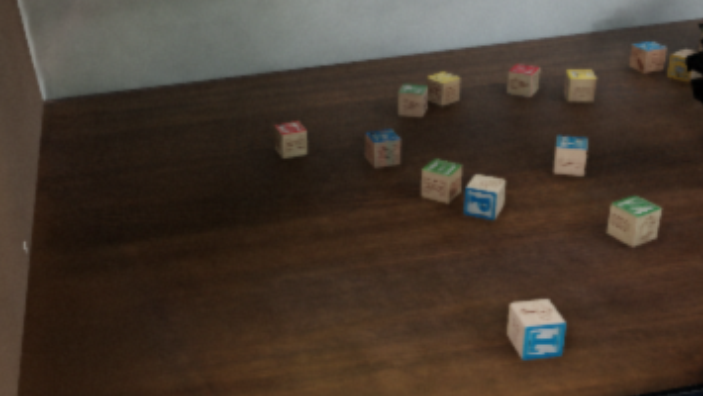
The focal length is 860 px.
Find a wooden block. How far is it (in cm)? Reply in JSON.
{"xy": [547, 337], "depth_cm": 61.1}
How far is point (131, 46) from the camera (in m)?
1.153
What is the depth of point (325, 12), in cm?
117.9
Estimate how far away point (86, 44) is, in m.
1.142
